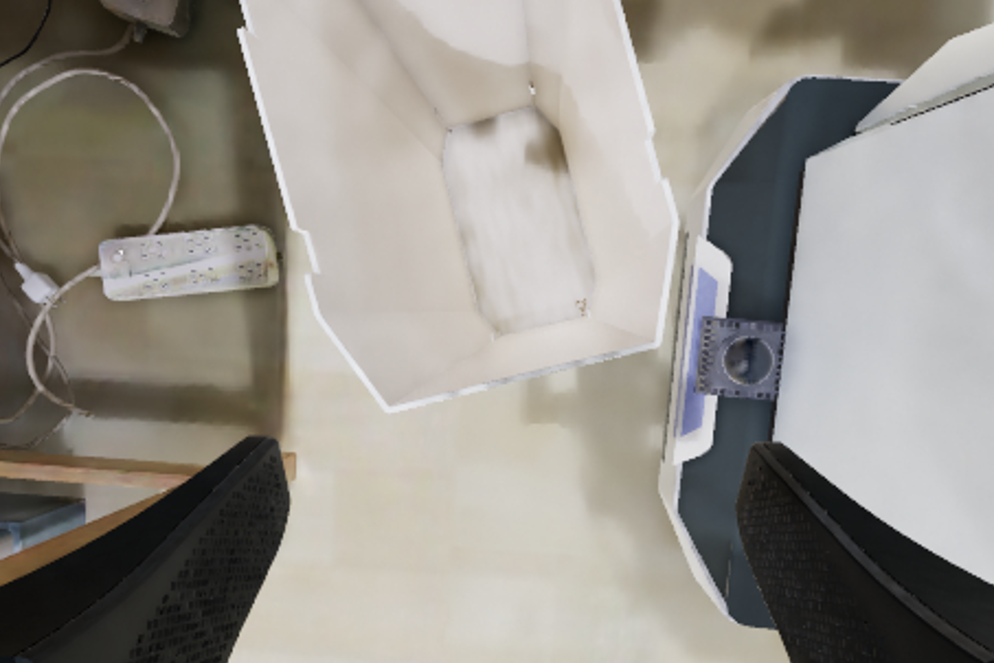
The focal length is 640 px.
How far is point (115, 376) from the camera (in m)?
0.812
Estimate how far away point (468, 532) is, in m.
0.802
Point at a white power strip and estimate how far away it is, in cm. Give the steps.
Pixel: (211, 249)
Edge pixels: (96, 271), (282, 253)
Size in the image = √((282 - 96)² + (271 - 253)²) = 187 px
Physical size ≈ 22.2 cm
Distance = focal length × physical size / size in the image = 640 × 22.2 / 187 = 76.0 cm
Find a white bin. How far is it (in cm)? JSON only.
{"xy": [477, 203], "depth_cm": 76.2}
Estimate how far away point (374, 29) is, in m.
0.507
